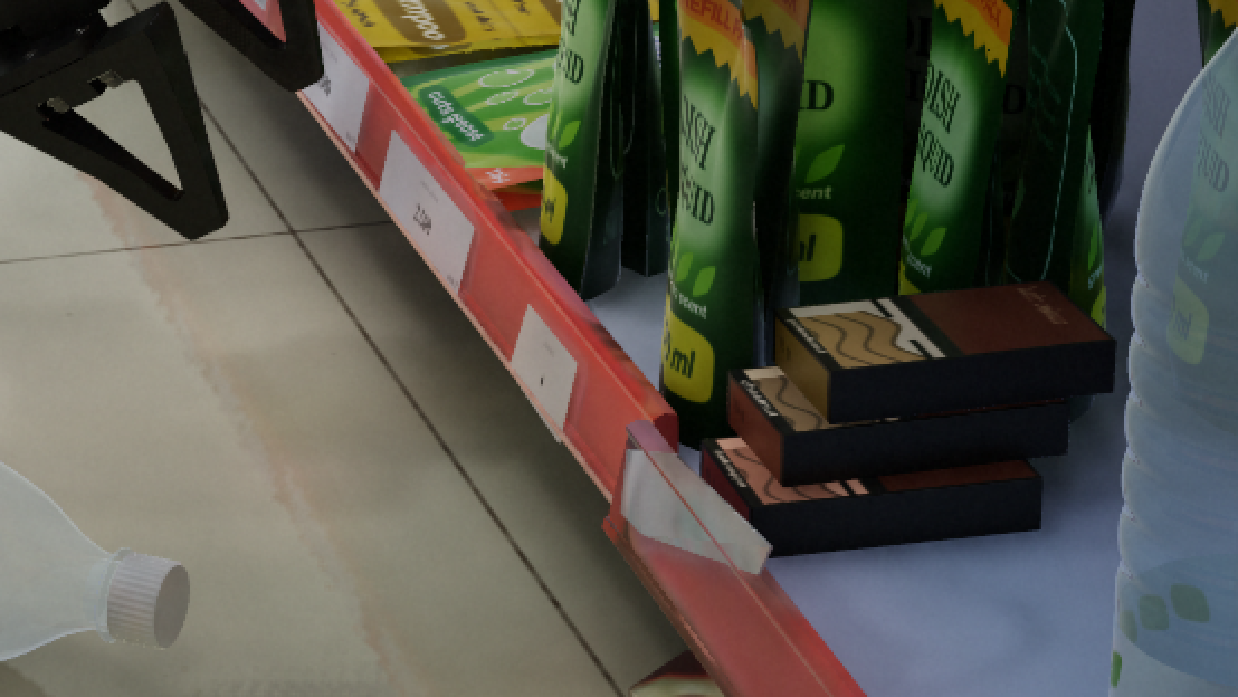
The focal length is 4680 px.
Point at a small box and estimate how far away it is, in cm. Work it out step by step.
Position in the image: (959, 369)
Edge pixels: (780, 369), (1109, 332)
Size in the image = √((1109 - 780)² + (369 - 332)²) = 331 px
True size ≈ 10.3 cm
Distance = focal length · true size / size in the image = 4680 · 10.3 / 331 = 145.6 cm
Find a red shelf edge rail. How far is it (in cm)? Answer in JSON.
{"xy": [626, 398], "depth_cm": 153.3}
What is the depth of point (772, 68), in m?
1.528
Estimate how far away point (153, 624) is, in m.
1.557
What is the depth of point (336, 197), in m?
2.015
